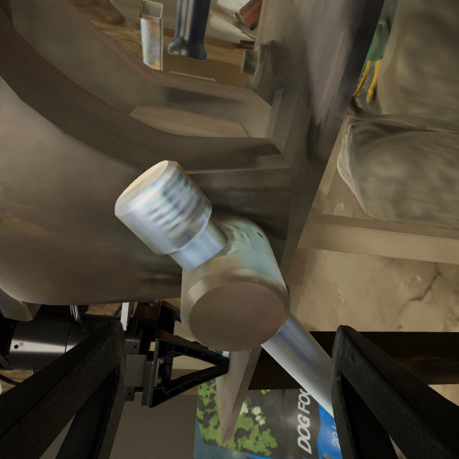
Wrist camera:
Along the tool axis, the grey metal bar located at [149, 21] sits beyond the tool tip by 27.9 cm.
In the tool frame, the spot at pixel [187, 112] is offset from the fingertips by 2.9 cm left, 4.7 cm up and 15.9 cm forward.
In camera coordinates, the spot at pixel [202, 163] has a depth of 13.8 cm.
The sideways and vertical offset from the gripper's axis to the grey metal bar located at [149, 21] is 7.5 cm left and 11.2 cm up.
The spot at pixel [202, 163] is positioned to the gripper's left.
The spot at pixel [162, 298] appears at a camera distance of 15.6 cm.
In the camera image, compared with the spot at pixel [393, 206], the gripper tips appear lower.
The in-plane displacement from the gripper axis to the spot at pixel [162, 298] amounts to 3.3 cm left and 2.8 cm down.
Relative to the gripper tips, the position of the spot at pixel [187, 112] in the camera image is higher.
